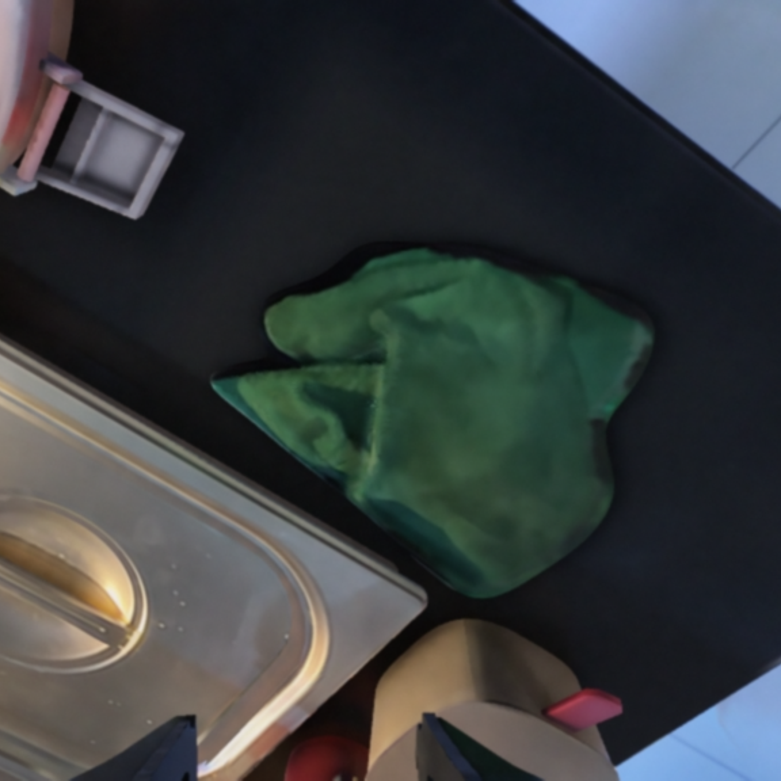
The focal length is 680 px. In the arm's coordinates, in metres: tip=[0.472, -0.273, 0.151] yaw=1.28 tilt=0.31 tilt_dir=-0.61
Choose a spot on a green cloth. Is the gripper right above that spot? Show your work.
Green cloth: pixel (403, 359)
Where the gripper would land: (346, 390)
Offset right in the image: about 0.024 m
Offset up in the image: about 0.017 m
Image right, in the arm's axes = (cos(yaw), sin(yaw)) = (cos(1.28), sin(1.28)) = (0.287, 0.958)
Image up, in the arm's axes = (-sin(yaw), cos(yaw)) = (-0.958, 0.287)
Move = offset right * image right + offset up * image up = 0.024 * (0.287, 0.958) + 0.017 * (-0.958, 0.287) = (-0.009, 0.028) m
Target = tip + move = (0.472, -0.273) + (-0.009, 0.028) = (0.463, -0.245) m
Distance to move = sqrt((-0.009)^2 + 0.028^2) = 0.029 m
Lined up (within 0.02 m)? 0.029 >= 0.02, so no
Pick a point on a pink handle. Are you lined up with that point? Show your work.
Pink handle: pixel (581, 713)
Where the gripper would land: (346, 390)
Offset right in the image: about 0.109 m
Offset up in the image: about -0.127 m
Image right, in the arm's axes = (cos(yaw), sin(yaw)) = (cos(1.28), sin(1.28)) = (0.287, 0.958)
Image up, in the arm's axes = (-sin(yaw), cos(yaw)) = (-0.958, 0.287)
Move = offset right * image right + offset up * image up = 0.109 * (0.287, 0.958) + (-0.127) * (-0.958, 0.287) = (0.153, 0.068) m
Target = tip + move = (0.472, -0.273) + (0.153, 0.068) = (0.625, -0.205) m
Distance to move = sqrt(0.153^2 + 0.068^2) = 0.167 m
Lined up (within 0.02 m)? 0.167 >= 0.02, so no
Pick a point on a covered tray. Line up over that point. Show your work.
Covered tray: pixel (231, 719)
Where the gripper would land: (346, 390)
Offset right in the image: about -0.062 m
Offset up in the image: about -0.208 m
Image right, in the arm's axes = (cos(yaw), sin(yaw)) = (cos(1.28), sin(1.28)) = (0.287, 0.958)
Image up, in the arm's axes = (-sin(yaw), cos(yaw)) = (-0.958, 0.287)
Move = offset right * image right + offset up * image up = -0.062 * (0.287, 0.958) + (-0.208) * (-0.958, 0.287) = (0.181, -0.119) m
Target = tip + move = (0.472, -0.273) + (0.181, -0.119) = (0.653, -0.392) m
Distance to move = sqrt(0.181^2 + (-0.119)^2) = 0.217 m
Lined up before the move (within 0.02 m)? 0.217 >= 0.02, so no
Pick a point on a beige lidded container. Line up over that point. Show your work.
Beige lidded container: pixel (514, 659)
Where the gripper would land: (346, 390)
Offset right in the image: about 0.087 m
Offset up in the image: about -0.135 m
Image right, in the arm's axes = (cos(yaw), sin(yaw)) = (cos(1.28), sin(1.28)) = (0.287, 0.958)
Image up, in the arm's axes = (-sin(yaw), cos(yaw)) = (-0.958, 0.287)
Move = offset right * image right + offset up * image up = 0.087 * (0.287, 0.958) + (-0.135) * (-0.958, 0.287) = (0.154, 0.045) m
Target = tip + move = (0.472, -0.273) + (0.154, 0.045) = (0.626, -0.228) m
Distance to move = sqrt(0.154^2 + 0.045^2) = 0.160 m
Lined up before the move (within 0.02 m)? 0.160 >= 0.02, so no
